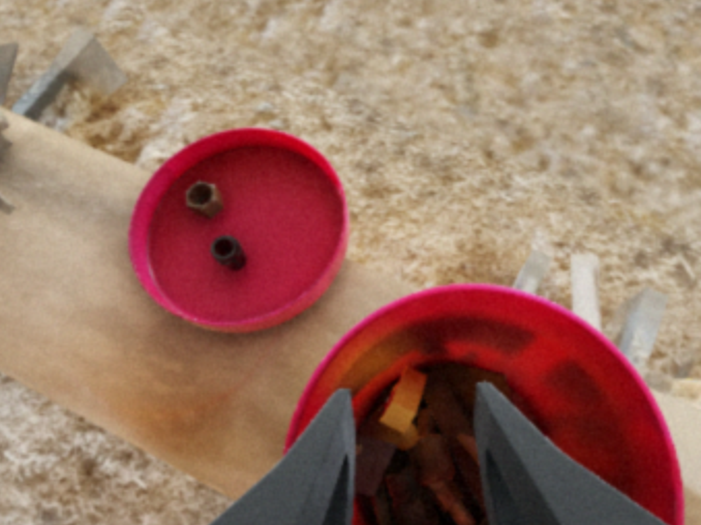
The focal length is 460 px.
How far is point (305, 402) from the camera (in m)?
0.142
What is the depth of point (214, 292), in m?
0.255
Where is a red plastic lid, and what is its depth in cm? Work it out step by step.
Location: (269, 189)
Endpoints: (128, 230), (349, 230)
Size in pixels = 349 - 128 = 221 px
True size ~ 12.2 cm
Distance = focal length * true size / size in pixels = 460 * 12.2 / 221 = 25.4 cm
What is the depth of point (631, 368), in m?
0.139
